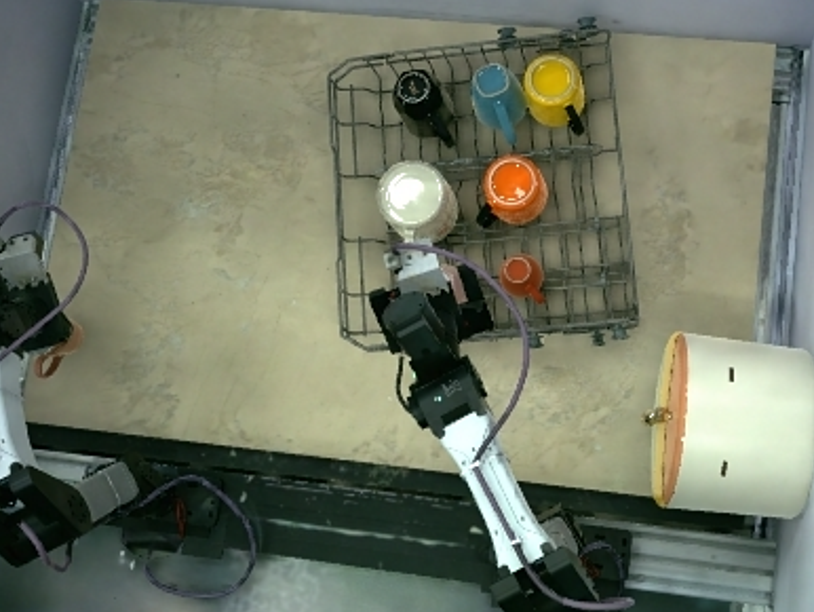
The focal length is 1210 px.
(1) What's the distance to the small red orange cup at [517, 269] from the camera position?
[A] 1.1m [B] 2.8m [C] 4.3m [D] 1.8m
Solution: [D]
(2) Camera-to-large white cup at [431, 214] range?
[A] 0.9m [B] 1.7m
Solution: [B]
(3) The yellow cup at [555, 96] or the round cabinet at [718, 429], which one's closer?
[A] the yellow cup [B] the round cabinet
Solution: [B]
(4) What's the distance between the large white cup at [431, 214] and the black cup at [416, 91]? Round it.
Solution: 0.2m
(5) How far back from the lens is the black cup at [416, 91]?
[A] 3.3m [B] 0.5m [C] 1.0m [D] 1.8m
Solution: [D]
